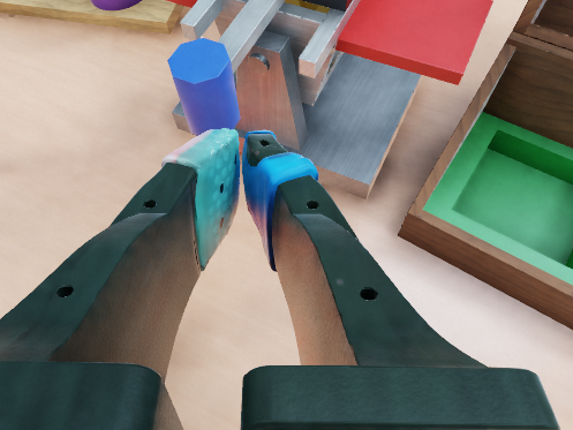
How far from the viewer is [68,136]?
21.3 cm

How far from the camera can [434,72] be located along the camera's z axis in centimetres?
13.9

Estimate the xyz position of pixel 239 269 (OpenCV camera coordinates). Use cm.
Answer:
(-2.0, 2.2, 17.8)

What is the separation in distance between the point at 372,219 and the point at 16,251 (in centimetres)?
15.3

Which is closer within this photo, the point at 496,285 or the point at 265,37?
the point at 265,37

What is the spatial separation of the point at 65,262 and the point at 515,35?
0.161m

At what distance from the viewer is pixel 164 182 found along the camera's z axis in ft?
0.276

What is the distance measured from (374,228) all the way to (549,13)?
0.106 m

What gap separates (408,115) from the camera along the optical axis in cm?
21.3

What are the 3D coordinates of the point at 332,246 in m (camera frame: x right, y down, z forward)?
(0.007, 0.005, 0.066)

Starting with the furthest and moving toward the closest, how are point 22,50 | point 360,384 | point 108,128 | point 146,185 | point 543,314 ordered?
point 22,50 > point 108,128 > point 543,314 > point 146,185 > point 360,384

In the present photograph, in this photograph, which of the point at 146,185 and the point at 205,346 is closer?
the point at 146,185

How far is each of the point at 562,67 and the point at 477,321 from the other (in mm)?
91

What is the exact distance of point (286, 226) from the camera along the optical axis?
86mm

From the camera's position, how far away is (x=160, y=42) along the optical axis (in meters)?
0.243

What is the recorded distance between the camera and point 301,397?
0.042 m

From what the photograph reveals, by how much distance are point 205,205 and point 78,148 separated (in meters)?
0.146

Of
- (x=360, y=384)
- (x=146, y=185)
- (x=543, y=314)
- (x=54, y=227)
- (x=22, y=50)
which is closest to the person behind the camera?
(x=360, y=384)

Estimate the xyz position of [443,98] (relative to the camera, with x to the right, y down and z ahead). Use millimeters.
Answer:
(74, -56, 217)

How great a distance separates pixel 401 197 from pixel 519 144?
4.9 cm

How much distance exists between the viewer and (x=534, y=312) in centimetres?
16.8

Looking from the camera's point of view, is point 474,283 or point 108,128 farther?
point 108,128

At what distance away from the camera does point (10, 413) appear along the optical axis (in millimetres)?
39
